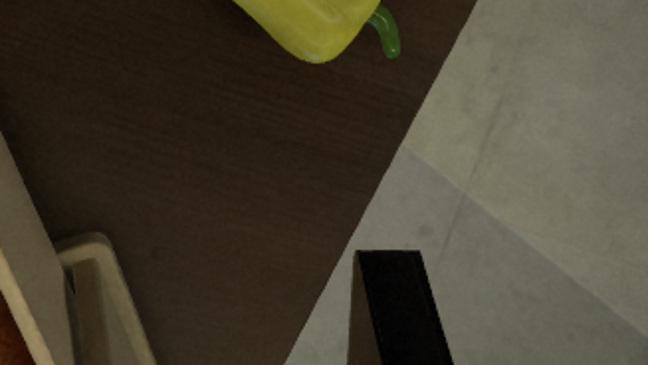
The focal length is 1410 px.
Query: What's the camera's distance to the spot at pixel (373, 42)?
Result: Somewhere near 49cm.
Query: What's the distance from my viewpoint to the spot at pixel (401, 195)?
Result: Roughly 142cm from the viewpoint.
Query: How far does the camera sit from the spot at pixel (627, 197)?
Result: Estimated at 149cm.
